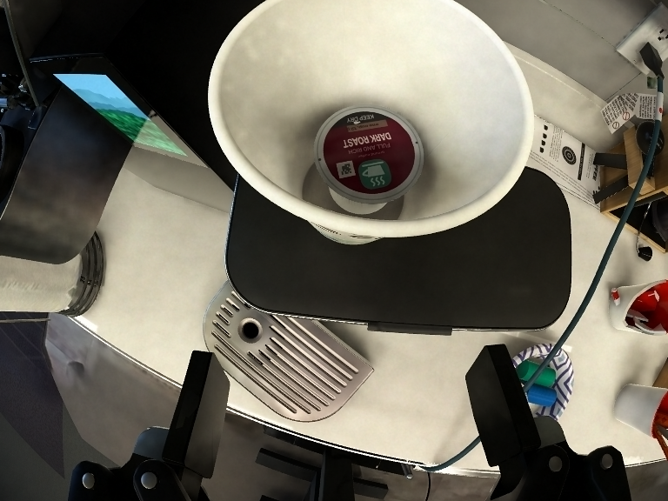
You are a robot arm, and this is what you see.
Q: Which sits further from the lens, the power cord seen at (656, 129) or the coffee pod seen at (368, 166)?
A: The power cord.
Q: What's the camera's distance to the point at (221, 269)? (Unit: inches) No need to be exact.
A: Approximately 15 in.
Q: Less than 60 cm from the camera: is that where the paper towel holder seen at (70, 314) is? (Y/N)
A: Y.
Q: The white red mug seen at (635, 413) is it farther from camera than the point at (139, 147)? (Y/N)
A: Y.
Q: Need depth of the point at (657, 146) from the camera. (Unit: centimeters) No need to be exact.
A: Approximately 23 cm.
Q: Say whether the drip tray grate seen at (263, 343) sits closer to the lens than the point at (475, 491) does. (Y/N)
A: Y.
